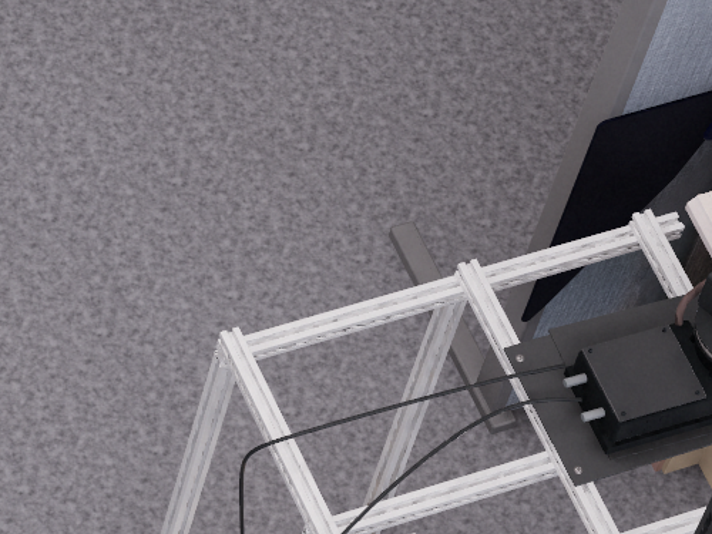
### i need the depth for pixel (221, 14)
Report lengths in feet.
18.4 ft.

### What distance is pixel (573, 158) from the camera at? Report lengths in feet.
16.4 ft.

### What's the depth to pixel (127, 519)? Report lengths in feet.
17.1 ft.

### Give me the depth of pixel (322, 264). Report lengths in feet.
17.9 ft.

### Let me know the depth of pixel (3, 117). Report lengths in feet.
18.0 ft.

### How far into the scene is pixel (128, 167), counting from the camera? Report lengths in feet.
18.0 ft.

